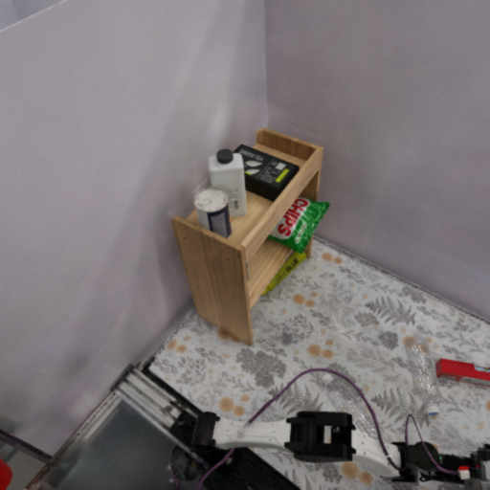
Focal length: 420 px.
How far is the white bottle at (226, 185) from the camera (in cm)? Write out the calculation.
True span ≈ 6.4 cm
Edge pixels: (216, 187), (244, 184)
Span in the image = √((244 − 216)² + (187 − 184)²) = 28 px
Depth = focal length × true span / span in the image = 420 × 6.4 / 28 = 96.0 cm
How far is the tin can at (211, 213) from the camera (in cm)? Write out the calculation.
True span ≈ 7.2 cm
Edge pixels: (197, 215), (229, 211)
Span in the image = √((229 − 197)² + (215 − 211)²) = 32 px
Depth = focal length × true span / span in the image = 420 × 7.2 / 32 = 94.5 cm
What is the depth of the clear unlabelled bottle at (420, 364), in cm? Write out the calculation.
True span ≈ 18.7 cm
Edge pixels: (414, 337), (431, 405)
Span in the image = √((431 − 414)² + (405 − 337)²) = 70 px
Depth = focal length × true span / span in the image = 420 × 18.7 / 70 = 112.2 cm
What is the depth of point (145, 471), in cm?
108.8
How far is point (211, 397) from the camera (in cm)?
119.2
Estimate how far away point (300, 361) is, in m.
1.244
